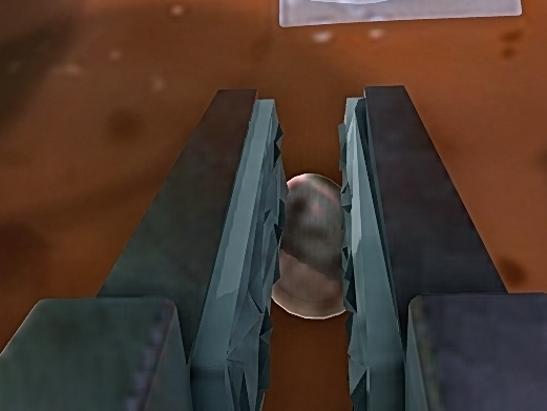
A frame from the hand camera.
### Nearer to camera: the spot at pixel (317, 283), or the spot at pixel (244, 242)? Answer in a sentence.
Comparing how far the spot at pixel (317, 283) and the spot at pixel (244, 242) are from the camera, the nearer is the spot at pixel (244, 242).

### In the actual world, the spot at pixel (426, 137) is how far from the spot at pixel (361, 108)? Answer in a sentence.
The spot at pixel (426, 137) and the spot at pixel (361, 108) sit about 11 millimetres from each other.

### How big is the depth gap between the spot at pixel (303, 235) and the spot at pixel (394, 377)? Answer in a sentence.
The spot at pixel (303, 235) is more remote from the camera than the spot at pixel (394, 377) by 40 millimetres.

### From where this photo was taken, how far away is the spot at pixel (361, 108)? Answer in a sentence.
The camera is separated from the spot at pixel (361, 108) by 65 millimetres.

